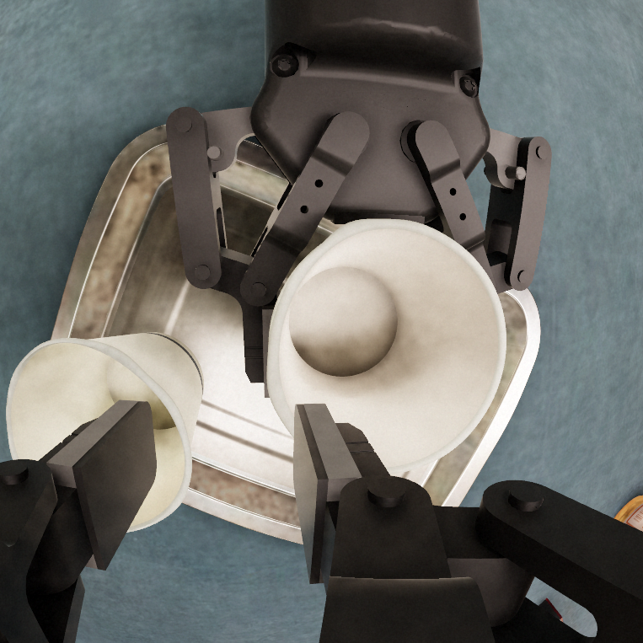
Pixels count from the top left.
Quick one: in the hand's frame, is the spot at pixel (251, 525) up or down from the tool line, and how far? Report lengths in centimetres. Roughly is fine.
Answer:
In gripper coordinates, the vertical correction needed to align with the spot at pixel (251, 525) is 10 cm down.
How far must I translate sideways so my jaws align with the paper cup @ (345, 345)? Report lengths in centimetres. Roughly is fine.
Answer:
It comes to 5 cm right.
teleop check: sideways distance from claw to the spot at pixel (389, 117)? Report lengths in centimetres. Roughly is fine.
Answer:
5 cm right, more or less.
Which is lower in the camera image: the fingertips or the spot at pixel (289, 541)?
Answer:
The spot at pixel (289, 541) is lower in the camera image.
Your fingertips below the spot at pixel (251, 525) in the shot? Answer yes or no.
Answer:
No.
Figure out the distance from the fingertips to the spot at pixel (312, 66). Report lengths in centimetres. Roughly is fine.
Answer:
The fingertips are 11 cm from the spot at pixel (312, 66).
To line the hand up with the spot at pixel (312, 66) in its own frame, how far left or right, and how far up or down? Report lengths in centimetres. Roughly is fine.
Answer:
To center the spot at pixel (312, 66) on the tool axis, the gripper moves 2 cm right and 10 cm up.
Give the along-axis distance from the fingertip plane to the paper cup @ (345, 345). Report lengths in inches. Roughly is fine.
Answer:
4 in ahead.
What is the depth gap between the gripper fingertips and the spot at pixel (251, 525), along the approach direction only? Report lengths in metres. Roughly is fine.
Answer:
0.10 m in the pointing direction.
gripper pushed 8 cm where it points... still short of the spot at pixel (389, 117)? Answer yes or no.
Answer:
No.
